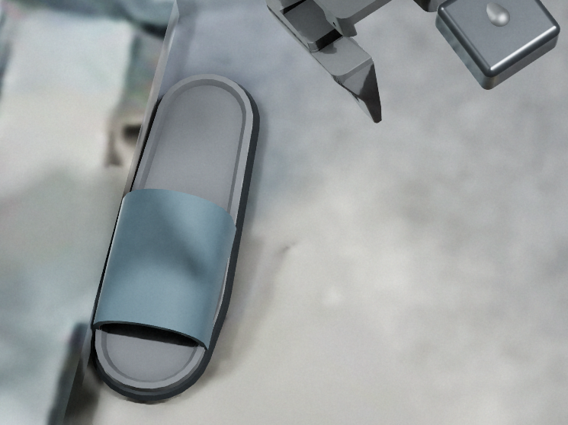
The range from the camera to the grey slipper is 1.75 m.
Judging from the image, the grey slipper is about 0.24 m long.
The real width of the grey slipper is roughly 0.09 m.
